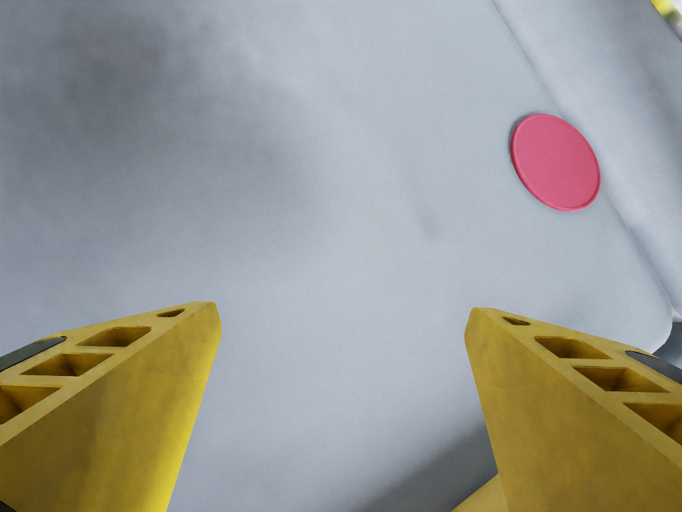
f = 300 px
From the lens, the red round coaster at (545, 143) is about 25.7cm away.
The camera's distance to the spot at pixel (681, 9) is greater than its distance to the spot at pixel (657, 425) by 29.1cm.
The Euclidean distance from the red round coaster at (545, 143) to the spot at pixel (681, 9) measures 29.2cm.
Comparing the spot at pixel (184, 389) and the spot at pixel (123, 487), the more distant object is the spot at pixel (184, 389).
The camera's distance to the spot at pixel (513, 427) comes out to 7.2cm.
